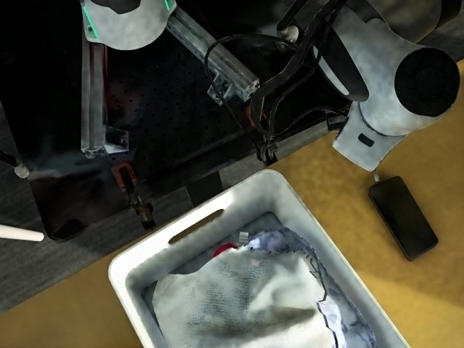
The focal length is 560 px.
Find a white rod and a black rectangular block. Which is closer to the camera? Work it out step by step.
White rod: at (3, 229), depth ≈ 162.2 cm
Black rectangular block: at (407, 219), depth ≈ 92.6 cm
Comparison: 92.6 < 162.2
Closer to the camera: black rectangular block
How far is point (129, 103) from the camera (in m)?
1.069
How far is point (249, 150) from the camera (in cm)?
101.4
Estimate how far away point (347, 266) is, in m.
0.761
